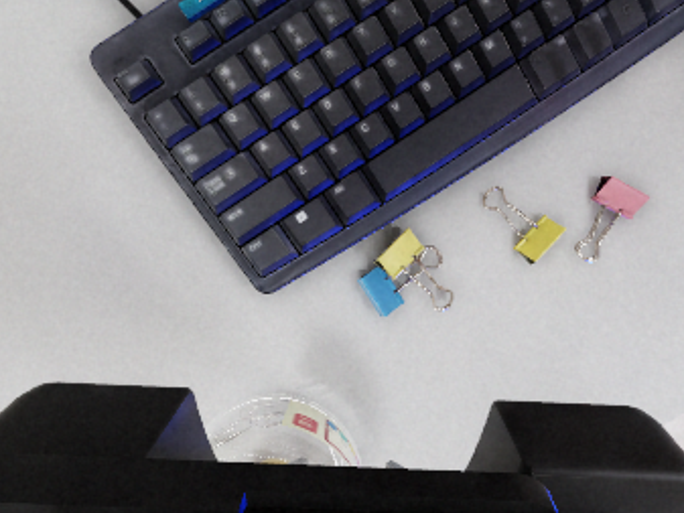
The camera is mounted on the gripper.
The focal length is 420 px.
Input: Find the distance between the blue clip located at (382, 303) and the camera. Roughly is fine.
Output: approx. 23 centimeters
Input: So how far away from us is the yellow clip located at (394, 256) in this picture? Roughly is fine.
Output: approx. 23 centimeters
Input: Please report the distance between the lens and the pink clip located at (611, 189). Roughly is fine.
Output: approx. 23 centimeters
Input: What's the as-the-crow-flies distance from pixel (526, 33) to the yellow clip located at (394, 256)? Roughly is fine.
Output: approx. 13 centimeters
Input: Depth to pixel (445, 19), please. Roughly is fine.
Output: approx. 21 centimeters
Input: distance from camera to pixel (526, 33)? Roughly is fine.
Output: approx. 21 centimeters
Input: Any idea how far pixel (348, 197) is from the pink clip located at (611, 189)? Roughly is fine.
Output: approx. 15 centimeters
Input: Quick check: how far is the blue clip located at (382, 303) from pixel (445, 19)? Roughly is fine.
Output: approx. 15 centimeters
